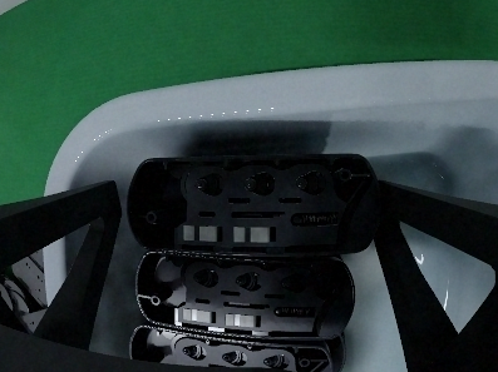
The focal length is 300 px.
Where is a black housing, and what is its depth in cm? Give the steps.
Pixel: (299, 209)
Endpoints: (253, 155), (255, 256)
Span in pixels = √((255 − 253)² + (256 − 155)²) = 101 px
Actual span ≈ 3.2 cm
Distance from the camera = focal length × actual span ÷ span in pixels = 300 × 3.2 ÷ 101 = 9.5 cm
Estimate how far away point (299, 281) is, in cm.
10.1
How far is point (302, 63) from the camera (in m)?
0.169
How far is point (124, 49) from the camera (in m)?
0.200
